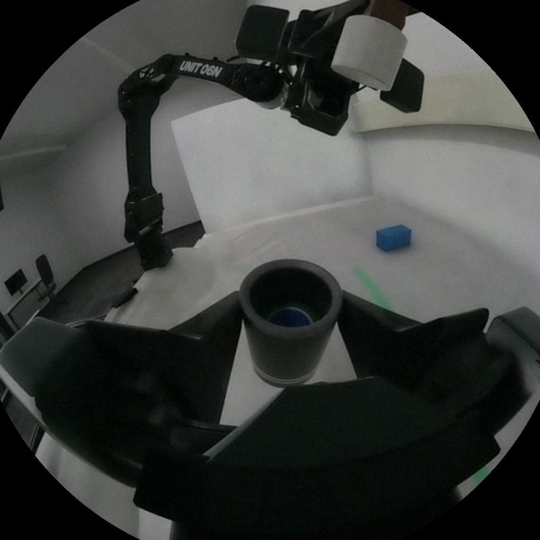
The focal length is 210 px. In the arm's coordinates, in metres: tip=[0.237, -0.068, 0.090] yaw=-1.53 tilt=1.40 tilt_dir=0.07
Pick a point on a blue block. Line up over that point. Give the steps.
Blue block: at (386, 235)
Going straight down, the gripper lands at: (294, 319)
Offset right in the image ≈ 0.220 m
Offset up in the image ≈ 0.290 m
Image right, in the arm's axes = (cos(yaw), sin(yaw)) = (cos(-1.53), sin(-1.53)) = (0.041, -0.999)
Image up, in the arm's axes = (-sin(yaw), cos(yaw)) = (0.999, 0.041)
Move = offset right × image right + offset up × image up = 0.220 × (0.041, -0.999) + 0.290 × (0.999, 0.041) = (0.299, -0.208) m
New position = tip + move = (0.237, -0.068) + (0.299, -0.208) = (0.536, -0.276) m
Distance to move = √(0.299² + (-0.208)²) = 0.364 m
Lined up before the move (within 0.02 m)? 0.364 ≥ 0.02, so no
